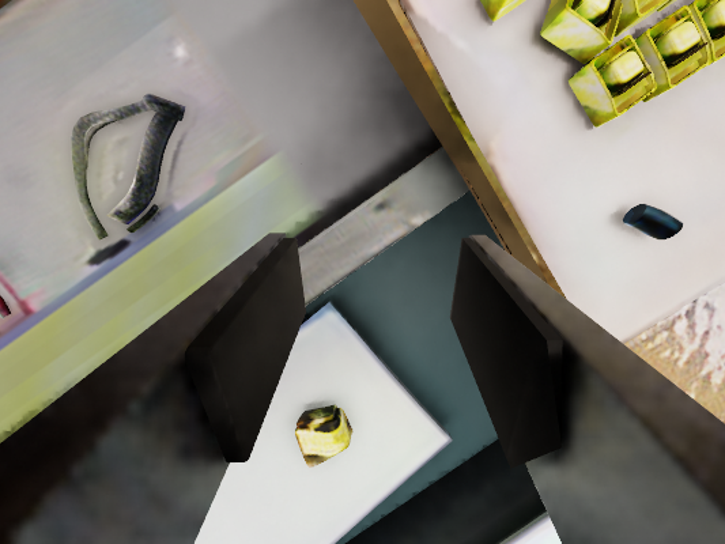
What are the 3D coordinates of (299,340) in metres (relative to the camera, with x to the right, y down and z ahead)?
(-0.038, 0.045, 0.184)

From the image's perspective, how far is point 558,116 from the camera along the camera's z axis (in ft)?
0.387

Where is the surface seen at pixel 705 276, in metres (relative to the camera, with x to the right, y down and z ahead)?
(0.171, 0.003, 0.124)

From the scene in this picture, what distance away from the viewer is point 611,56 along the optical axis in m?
0.104

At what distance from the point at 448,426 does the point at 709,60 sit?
23.7 centimetres

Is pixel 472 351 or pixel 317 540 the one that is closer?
pixel 472 351

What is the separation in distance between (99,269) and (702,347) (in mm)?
435

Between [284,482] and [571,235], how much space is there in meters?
0.229

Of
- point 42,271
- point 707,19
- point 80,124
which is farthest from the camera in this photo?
point 42,271

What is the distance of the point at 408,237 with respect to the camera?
189 mm

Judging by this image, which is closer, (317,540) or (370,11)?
(370,11)

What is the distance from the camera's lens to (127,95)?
0.253 m

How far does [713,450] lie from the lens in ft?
0.066

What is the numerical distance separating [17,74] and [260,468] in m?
0.371

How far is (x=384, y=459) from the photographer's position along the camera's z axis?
0.615 ft

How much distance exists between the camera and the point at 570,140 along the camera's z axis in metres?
0.119

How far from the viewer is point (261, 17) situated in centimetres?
24.2
